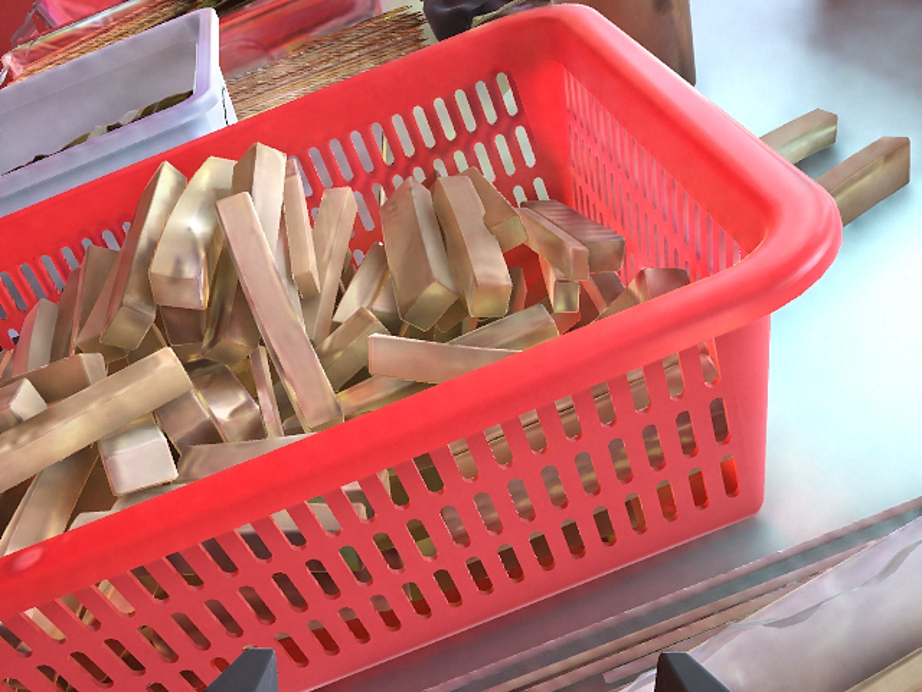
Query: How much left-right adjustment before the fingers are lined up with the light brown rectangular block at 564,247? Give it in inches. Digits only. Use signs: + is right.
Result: 1.7
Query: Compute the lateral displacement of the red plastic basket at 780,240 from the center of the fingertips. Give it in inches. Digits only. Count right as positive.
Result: 3.1
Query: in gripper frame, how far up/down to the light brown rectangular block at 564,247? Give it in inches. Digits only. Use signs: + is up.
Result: -2.3
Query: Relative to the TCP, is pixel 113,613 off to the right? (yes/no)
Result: no
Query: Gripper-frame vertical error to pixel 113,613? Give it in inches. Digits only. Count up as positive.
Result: -4.1
